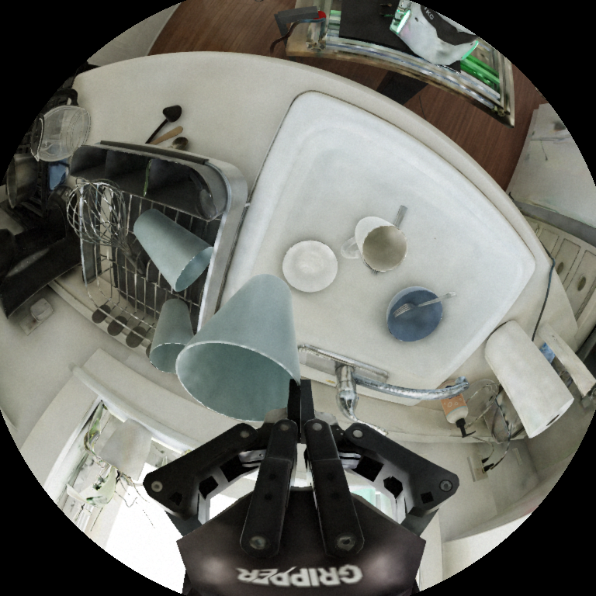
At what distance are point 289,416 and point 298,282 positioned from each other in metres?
0.486

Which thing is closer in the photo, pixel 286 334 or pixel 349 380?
pixel 286 334

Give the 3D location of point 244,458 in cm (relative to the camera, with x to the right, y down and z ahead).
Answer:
(-2.5, 7.4, 8.0)

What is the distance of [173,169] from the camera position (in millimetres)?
227

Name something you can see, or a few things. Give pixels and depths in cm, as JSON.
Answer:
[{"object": "light blue cup", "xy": [163, 245], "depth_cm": 26.2}, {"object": "blue-green cup", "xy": [227, 348], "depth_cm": 19.7}, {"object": "orchid", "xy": [130, 458], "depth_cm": 22.5}, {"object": "blue bowl", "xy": [421, 319], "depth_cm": 60.5}, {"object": "white paper towel roll", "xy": [522, 360], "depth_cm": 29.2}, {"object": "white dish", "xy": [309, 261], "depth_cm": 56.5}]

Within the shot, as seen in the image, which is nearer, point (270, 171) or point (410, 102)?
point (270, 171)

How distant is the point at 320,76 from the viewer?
8.51 inches

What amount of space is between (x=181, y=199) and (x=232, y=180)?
6.7 cm

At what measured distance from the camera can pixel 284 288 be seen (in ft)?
0.708

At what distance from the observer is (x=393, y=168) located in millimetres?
340

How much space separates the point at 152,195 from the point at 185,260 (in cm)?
9.8

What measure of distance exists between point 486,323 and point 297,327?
468 millimetres

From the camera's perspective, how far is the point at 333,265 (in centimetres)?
54.3

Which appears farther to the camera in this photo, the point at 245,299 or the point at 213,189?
the point at 213,189

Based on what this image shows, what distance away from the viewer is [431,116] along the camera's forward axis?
777 mm

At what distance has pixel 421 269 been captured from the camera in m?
0.548

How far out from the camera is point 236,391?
17.4 centimetres

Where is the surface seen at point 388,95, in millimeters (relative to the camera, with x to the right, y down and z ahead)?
(278, -622, 428)
